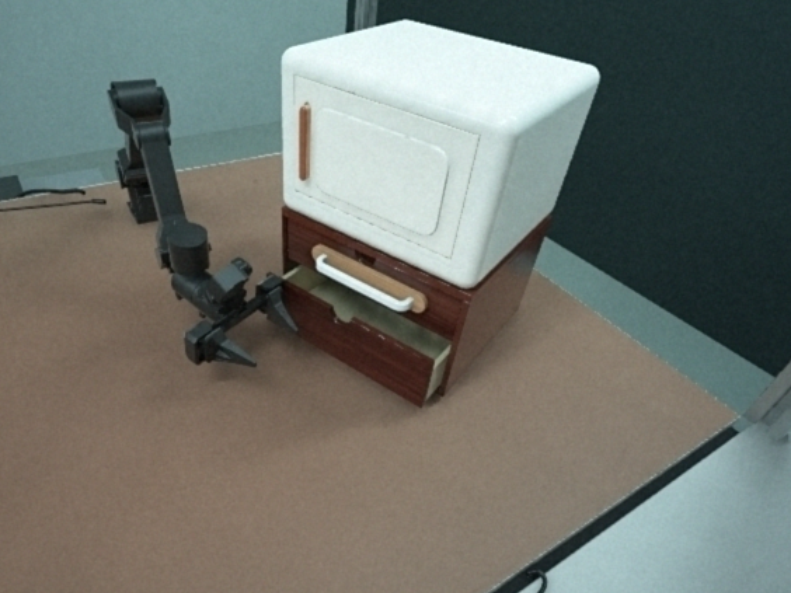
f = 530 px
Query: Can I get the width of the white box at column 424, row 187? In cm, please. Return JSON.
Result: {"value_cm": 42.5}
